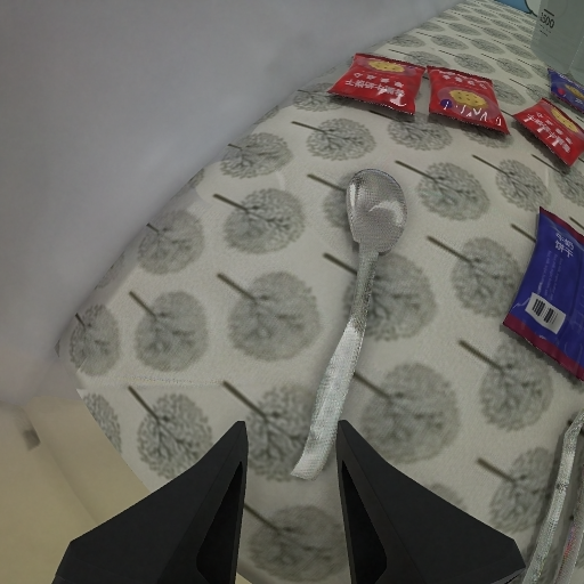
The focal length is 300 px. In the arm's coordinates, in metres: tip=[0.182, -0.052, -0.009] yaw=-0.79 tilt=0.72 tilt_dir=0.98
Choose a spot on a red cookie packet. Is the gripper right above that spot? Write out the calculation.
Red cookie packet: at (465, 98)
Spot straight below the gripper: (305, 425)
Offset right in the picture: about 0.145 m
Offset up in the picture: about 0.227 m
Picture right, in the arm's axes = (cos(yaw), sin(yaw)) = (cos(-0.79), sin(-0.79)) = (0.704, -0.710)
Picture up, in the arm's axes = (-sin(yaw), cos(yaw)) = (0.710, 0.704)
Move = offset right * picture right + offset up * picture up = 0.145 * (0.704, -0.710) + 0.227 * (0.710, 0.704) = (0.263, 0.057) m
Goal = tip + move = (0.182, -0.052) + (0.263, 0.057) = (0.445, 0.005) m
Length of the move = sqrt(0.263^2 + 0.057^2) = 0.269 m
Lined up (within 0.02 m)? 0.269 >= 0.02, so no
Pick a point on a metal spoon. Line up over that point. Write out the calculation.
Metal spoon: at (374, 213)
Spot straight below the gripper: (305, 425)
Offset right in the picture: about 0.045 m
Offset up in the picture: about 0.116 m
Picture right, in the arm's axes = (cos(yaw), sin(yaw)) = (cos(-0.79), sin(-0.79)) = (0.704, -0.710)
Picture up, in the arm's axes = (-sin(yaw), cos(yaw)) = (0.710, 0.704)
Move = offset right * picture right + offset up * picture up = 0.045 * (0.704, -0.710) + 0.116 * (0.710, 0.704) = (0.114, 0.050) m
Goal = tip + move = (0.182, -0.052) + (0.114, 0.050) = (0.296, -0.002) m
Length of the move = sqrt(0.114^2 + 0.050^2) = 0.124 m
Lined up to begin with (within 0.02 m)? 0.124 >= 0.02, so no
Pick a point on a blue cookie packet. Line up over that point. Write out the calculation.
Blue cookie packet: at (561, 91)
Spot straight below the gripper: (305, 425)
Offset right in the picture: about 0.307 m
Offset up in the picture: about 0.286 m
Picture right, in the arm's axes = (cos(yaw), sin(yaw)) = (cos(-0.79), sin(-0.79)) = (0.704, -0.710)
Picture up, in the arm's axes = (-sin(yaw), cos(yaw)) = (0.710, 0.704)
Move = offset right * picture right + offset up * picture up = 0.307 * (0.704, -0.710) + 0.286 * (0.710, 0.704) = (0.419, -0.017) m
Goal = tip + move = (0.182, -0.052) + (0.419, -0.017) = (0.601, -0.069) m
Length of the move = sqrt(0.419^2 + (-0.017)^2) = 0.419 m
Lined up to begin with (within 0.02 m)? 0.419 >= 0.02, so no
